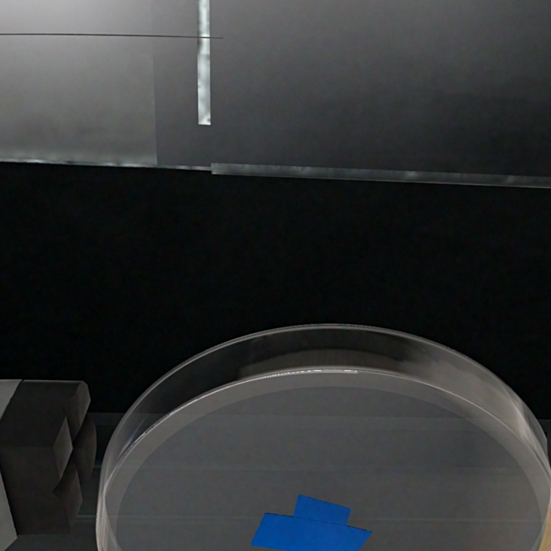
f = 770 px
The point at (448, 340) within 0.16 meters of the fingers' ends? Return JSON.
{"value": false}
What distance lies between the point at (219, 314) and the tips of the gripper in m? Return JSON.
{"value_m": 0.20}
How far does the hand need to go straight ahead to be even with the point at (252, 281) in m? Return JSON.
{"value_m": 0.17}
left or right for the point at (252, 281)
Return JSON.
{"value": "left"}
